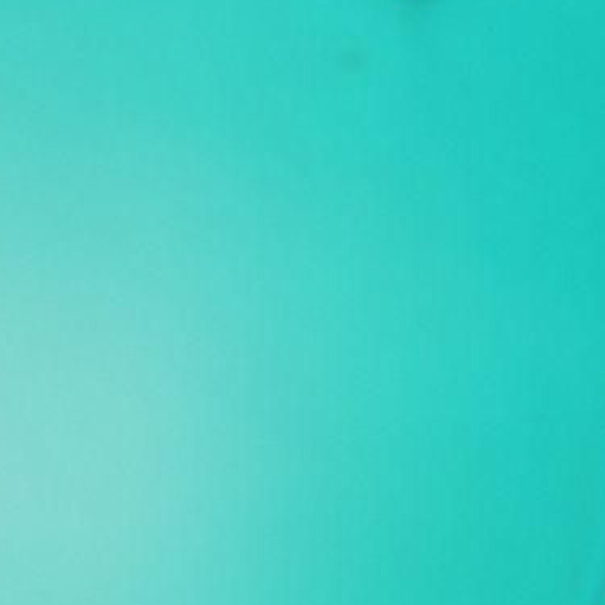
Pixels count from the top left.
In camera coordinates, the surface at (439, 483) has a depth of 17.7 centimetres.
A string stretched from the surface at (166, 365) to the surface at (92, 149) would measure 3.3 centimetres.
The picture puts the surface at (358, 444) at a depth of 17.3 centimetres.
The surface at (166, 365) has a depth from the camera of 16.6 centimetres.
The distance between the lens and the surface at (234, 299) is 16.2 centimetres.
